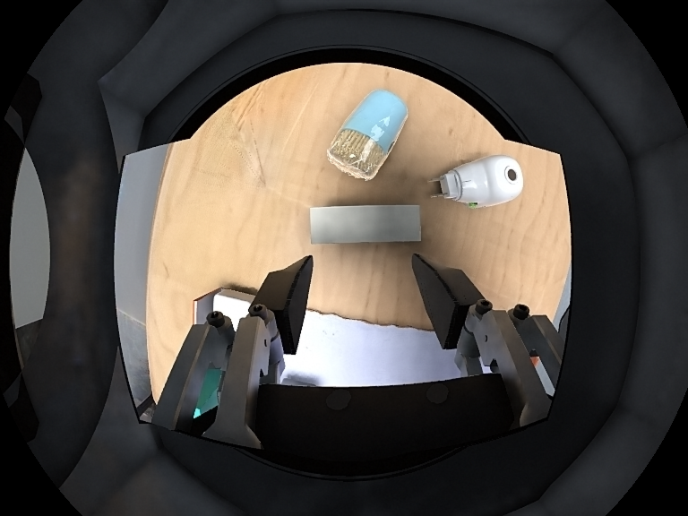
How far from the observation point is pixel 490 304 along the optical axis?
0.222 feet

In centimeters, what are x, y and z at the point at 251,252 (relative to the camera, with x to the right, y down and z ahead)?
(-8.3, -0.5, 21.6)

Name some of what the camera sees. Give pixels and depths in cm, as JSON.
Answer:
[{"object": "white plug", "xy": [485, 175], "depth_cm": 15.8}, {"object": "light blue toothpick holder", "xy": [394, 119], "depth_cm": 16.6}, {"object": "white box", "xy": [354, 219], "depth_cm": 15.8}]

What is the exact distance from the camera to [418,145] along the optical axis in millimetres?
203

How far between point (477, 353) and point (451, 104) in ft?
0.746

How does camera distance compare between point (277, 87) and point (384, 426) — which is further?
point (277, 87)

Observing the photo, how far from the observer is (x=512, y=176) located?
150 millimetres

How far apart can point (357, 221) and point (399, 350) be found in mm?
134

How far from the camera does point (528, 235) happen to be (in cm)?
21.0

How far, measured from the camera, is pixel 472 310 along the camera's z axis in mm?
70

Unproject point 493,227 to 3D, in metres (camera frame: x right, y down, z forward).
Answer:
(0.141, -0.029, 0.210)

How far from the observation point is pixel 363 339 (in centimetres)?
22.1

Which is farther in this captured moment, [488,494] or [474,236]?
[474,236]

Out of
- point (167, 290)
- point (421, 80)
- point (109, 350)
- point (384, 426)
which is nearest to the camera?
point (109, 350)

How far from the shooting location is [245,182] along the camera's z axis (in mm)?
209

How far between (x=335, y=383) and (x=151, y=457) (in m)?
0.242

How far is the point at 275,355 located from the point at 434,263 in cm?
7.7

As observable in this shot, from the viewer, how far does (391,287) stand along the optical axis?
0.218 meters
